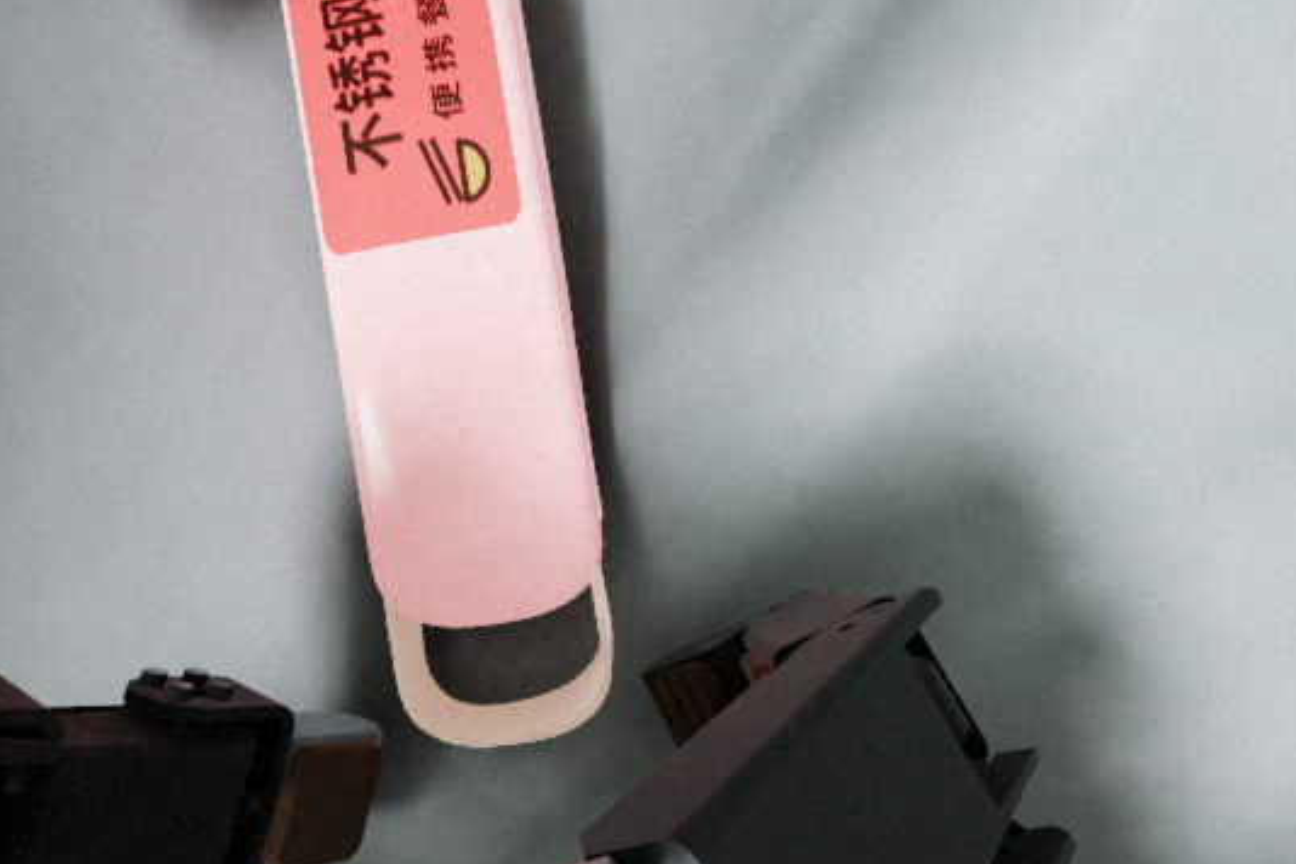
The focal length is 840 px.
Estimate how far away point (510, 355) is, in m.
0.142
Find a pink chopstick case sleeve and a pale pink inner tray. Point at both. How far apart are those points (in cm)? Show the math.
Pink chopstick case sleeve: pixel (455, 442), depth ≈ 14.2 cm
Pale pink inner tray: pixel (547, 709), depth ≈ 15.1 cm
Gap in the image plane ≈ 5.1 cm
Depth gap = 15.1 − 14.2 = 0.9 cm
Straight-line distance = √(gap in the image plane² + depth gap²) = √(5.1² + 0.9²) = 5.2 cm
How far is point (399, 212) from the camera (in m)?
0.144
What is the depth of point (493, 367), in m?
0.142
